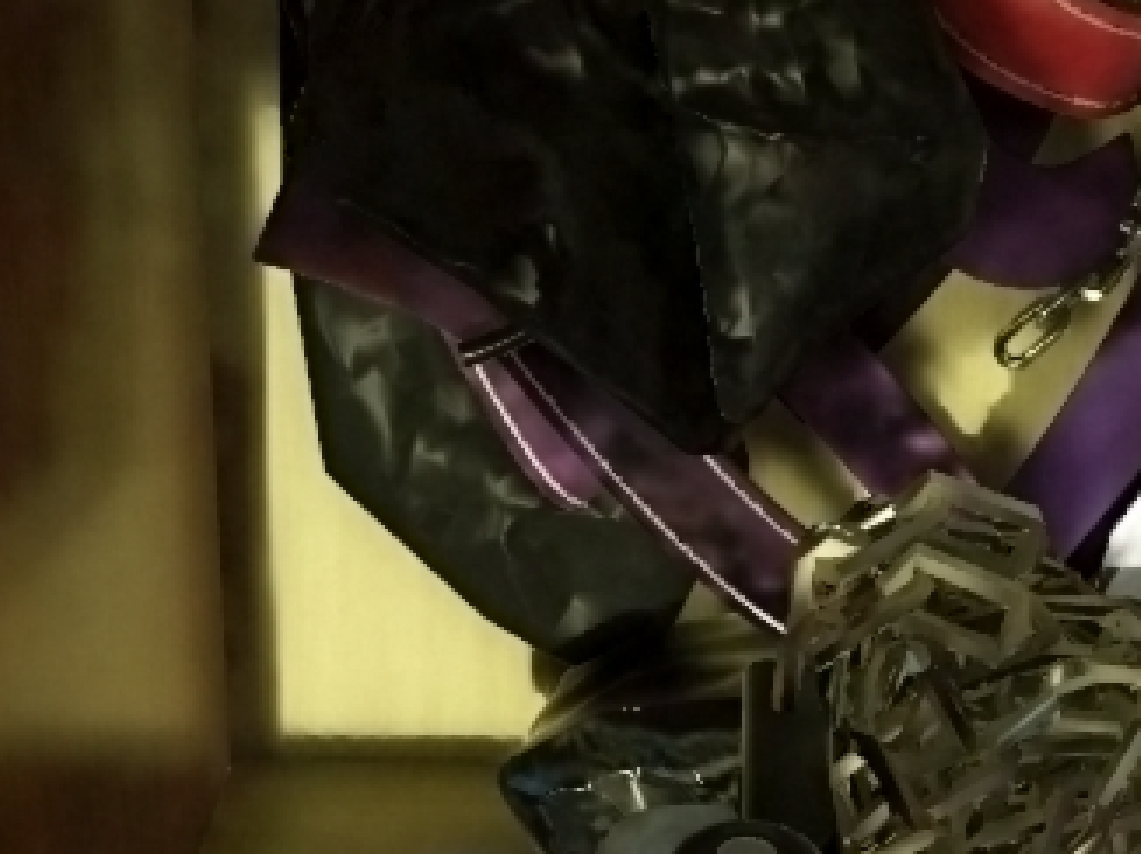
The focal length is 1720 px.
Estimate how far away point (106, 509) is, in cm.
29.5
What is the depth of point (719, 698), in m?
0.362
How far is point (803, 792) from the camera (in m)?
0.138
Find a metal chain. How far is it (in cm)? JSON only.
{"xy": [1034, 764], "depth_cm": 16.6}
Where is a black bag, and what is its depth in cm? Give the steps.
Location: (806, 187)
Edges: (675, 137), (965, 86)
Size in the image = sqrt((965 - 675)**2 + (137 - 86)**2) = 294 px
True size ~ 5.4 cm
Distance from the camera = focal length * true size / size in the image = 1720 * 5.4 / 294 = 31.6 cm
